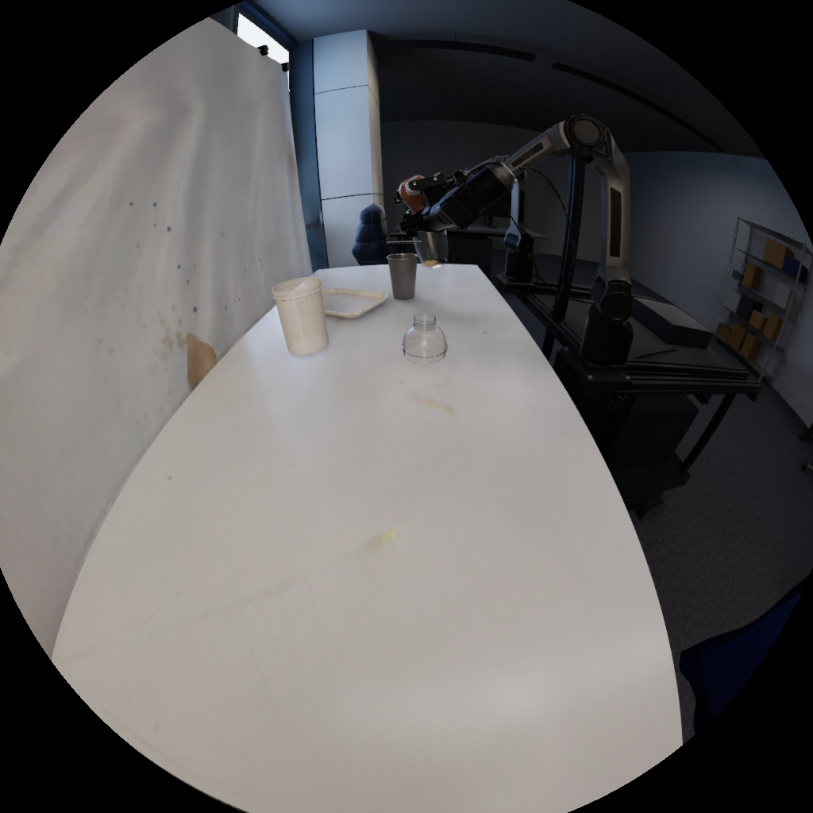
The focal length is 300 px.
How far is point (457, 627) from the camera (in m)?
0.209
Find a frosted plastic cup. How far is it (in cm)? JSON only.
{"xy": [294, 310], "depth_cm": 51.5}
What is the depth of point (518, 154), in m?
0.327
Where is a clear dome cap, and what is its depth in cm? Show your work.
Location: (428, 350)
Edge pixels: (424, 313), (424, 363)
Size in pixels = 363 - 313 = 50 px
Physical size: about 9.4 cm
Depth = focal length * physical size / size in pixels = 300 * 9.4 / 50 = 56.4 cm
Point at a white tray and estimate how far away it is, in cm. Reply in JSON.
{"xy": [348, 304], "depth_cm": 80.3}
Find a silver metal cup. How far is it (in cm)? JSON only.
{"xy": [401, 277], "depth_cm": 76.8}
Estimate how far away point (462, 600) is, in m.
0.229
